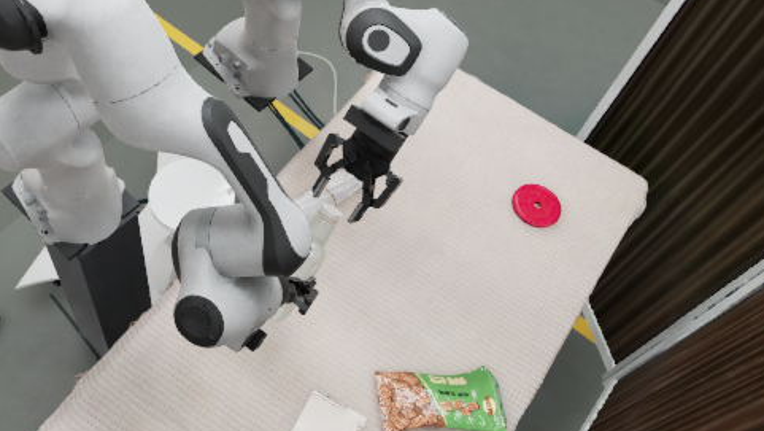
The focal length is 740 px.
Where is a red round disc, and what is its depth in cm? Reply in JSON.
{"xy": [529, 193], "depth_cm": 151.3}
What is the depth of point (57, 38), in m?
0.808
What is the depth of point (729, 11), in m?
1.463
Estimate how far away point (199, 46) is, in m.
2.544
